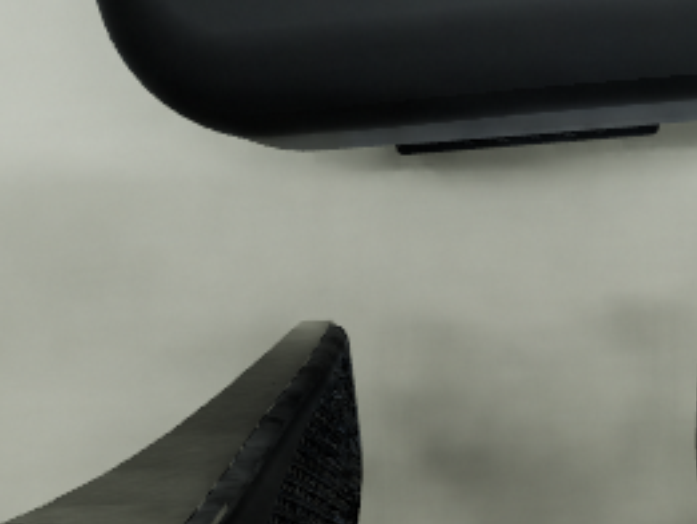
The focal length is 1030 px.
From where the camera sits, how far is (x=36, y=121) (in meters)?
0.154

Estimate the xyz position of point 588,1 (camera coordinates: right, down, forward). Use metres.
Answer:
(0.020, -0.021, 0.084)

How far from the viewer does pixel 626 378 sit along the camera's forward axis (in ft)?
0.474

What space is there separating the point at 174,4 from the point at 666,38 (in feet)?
0.133

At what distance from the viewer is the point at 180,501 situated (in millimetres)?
79

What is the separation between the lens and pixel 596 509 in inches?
5.81

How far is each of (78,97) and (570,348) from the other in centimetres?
7.7

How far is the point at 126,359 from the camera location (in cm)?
15.6

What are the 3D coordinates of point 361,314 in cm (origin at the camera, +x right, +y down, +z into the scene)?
(0.2, 0.8, 15.0)

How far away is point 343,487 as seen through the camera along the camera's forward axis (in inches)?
4.57

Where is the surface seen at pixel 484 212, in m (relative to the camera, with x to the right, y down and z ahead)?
(0.019, -0.007, 0.145)

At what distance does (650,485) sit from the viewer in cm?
14.6

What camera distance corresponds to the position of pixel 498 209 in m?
0.145

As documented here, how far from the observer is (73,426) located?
159mm
